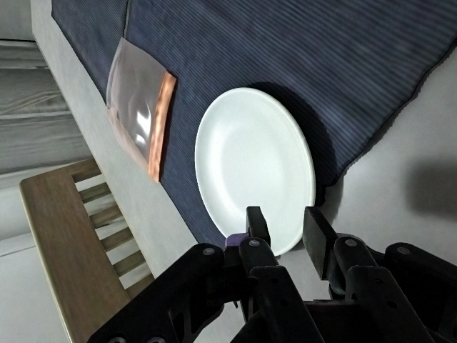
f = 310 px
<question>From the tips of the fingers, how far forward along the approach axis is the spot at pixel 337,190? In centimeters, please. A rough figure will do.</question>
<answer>4 cm</answer>
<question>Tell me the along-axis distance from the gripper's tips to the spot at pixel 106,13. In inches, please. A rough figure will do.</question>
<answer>13 in</answer>
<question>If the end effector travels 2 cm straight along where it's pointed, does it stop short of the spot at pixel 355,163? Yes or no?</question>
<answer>yes</answer>
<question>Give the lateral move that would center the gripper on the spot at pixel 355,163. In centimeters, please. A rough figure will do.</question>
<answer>5 cm right</answer>
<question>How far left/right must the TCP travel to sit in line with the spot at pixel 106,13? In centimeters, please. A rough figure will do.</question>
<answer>20 cm left</answer>
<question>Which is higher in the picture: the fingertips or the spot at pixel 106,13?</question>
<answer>the spot at pixel 106,13</answer>
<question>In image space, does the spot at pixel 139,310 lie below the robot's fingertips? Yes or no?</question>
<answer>yes</answer>
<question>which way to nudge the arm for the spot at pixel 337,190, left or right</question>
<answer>right</answer>
